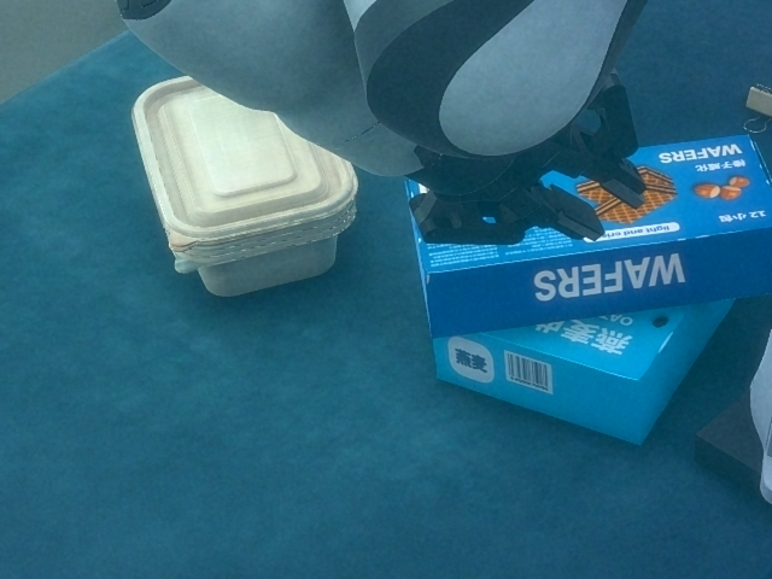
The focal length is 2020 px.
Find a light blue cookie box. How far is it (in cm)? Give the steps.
Location: (615, 380)
Opposite edges: (583, 318), (598, 431)
Span in the image = √((598 - 583)² + (431 - 318)²) = 114 px
Physical span ≈ 6.6 cm
Distance = focal length × physical span / span in the image = 2020 × 6.6 / 114 = 116.9 cm
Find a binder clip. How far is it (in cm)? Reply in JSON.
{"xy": [754, 103], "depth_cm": 136.9}
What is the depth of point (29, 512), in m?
1.172
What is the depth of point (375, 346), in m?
1.243
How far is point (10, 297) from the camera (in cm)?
132.2
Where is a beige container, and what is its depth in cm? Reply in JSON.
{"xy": [230, 258], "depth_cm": 124.6}
